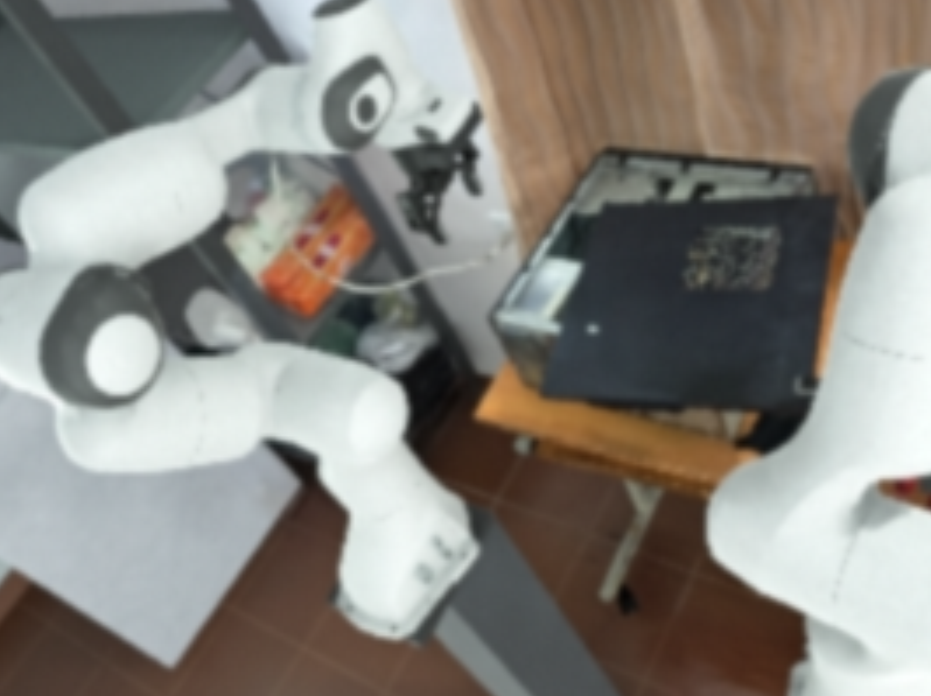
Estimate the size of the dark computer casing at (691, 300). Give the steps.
True size ≈ 36.1 cm
Edge pixels: (571, 297), (825, 304)
Size in the image = sqrt((825 - 571)^2 + (304 - 297)^2) = 254 px
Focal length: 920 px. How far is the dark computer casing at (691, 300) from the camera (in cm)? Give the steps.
Distance = focal length * true size / size in the image = 920 * 36.1 / 254 = 130.8 cm
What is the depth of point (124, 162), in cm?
79.4
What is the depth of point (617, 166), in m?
1.571
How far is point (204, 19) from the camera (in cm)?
177.7
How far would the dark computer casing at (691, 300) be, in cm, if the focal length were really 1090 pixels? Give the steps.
Distance = focal length * true size / size in the image = 1090 * 36.1 / 254 = 154.9 cm
